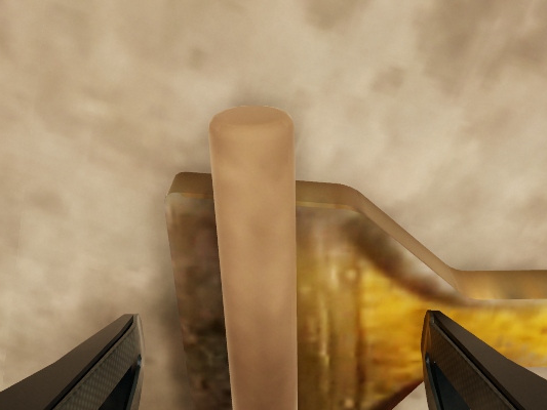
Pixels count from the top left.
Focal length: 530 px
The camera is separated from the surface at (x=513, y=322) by 15 centimetres.
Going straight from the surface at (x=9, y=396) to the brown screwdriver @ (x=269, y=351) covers 6 centimetres.
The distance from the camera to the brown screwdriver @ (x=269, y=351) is 13 centimetres.
